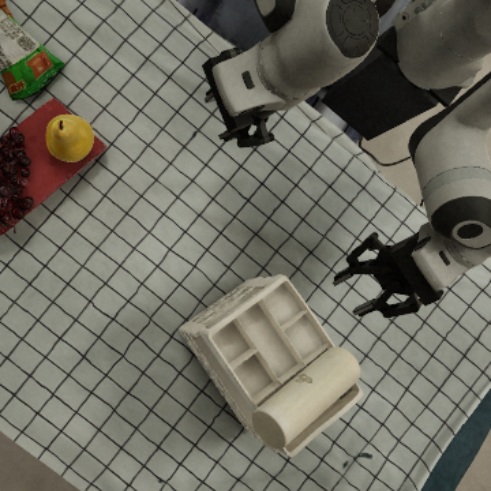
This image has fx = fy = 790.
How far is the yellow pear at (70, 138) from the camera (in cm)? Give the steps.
Physical span ≈ 7.3 cm
Opposite edges: (70, 114), (70, 162)
Apparent span = 162 - 114 = 48 px
Distance = focal length · physical span / apparent span = 790 · 7.3 / 48 = 120.1 cm
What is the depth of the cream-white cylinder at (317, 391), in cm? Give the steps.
Physical span ≈ 6.0 cm
Opposite edges: (301, 372), (329, 405)
Apparent span = √((329 - 301)² + (405 - 372)²) = 43 px
Distance = focal length · physical span / apparent span = 790 · 6.0 / 43 = 110.2 cm
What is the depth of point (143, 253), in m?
1.330
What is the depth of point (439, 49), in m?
1.322
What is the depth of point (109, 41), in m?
1.337
